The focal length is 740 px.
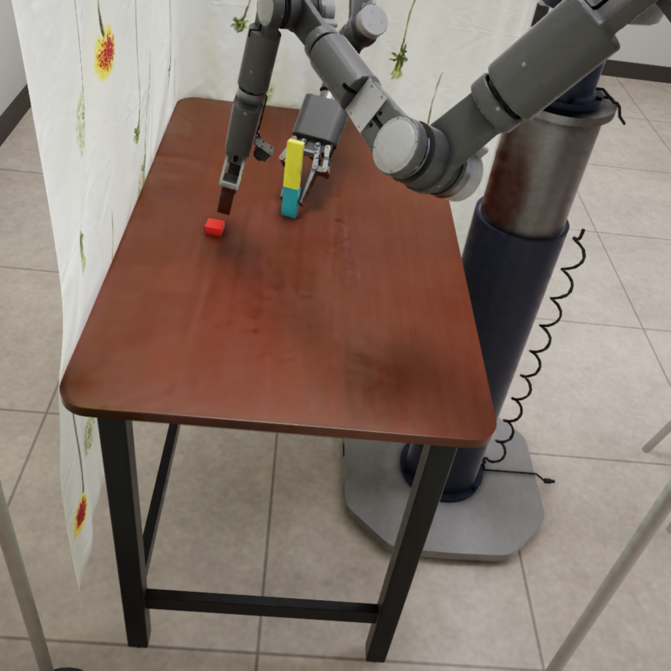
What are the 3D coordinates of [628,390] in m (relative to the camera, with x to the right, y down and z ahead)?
(0.891, 0.169, 2.253)

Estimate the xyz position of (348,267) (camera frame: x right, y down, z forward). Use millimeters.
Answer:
(22, -117, 1279)

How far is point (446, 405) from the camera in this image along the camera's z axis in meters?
1.052

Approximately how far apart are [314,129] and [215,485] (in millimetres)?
904

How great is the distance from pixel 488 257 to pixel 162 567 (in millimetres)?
967

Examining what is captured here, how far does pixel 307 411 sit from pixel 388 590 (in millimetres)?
499

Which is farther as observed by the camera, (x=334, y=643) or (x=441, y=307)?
(x=334, y=643)

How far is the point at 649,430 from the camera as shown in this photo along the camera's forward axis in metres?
2.132

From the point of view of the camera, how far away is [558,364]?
231.1cm

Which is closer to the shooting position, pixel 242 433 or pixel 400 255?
pixel 400 255

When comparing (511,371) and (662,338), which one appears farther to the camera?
(662,338)

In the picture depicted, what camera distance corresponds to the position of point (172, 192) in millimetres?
1398

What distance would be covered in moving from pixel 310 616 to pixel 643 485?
1.041m

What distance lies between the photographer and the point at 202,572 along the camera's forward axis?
1.630 m

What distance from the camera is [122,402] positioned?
98.4 centimetres

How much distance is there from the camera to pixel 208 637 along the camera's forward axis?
1521mm

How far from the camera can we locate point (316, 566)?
1.674 meters
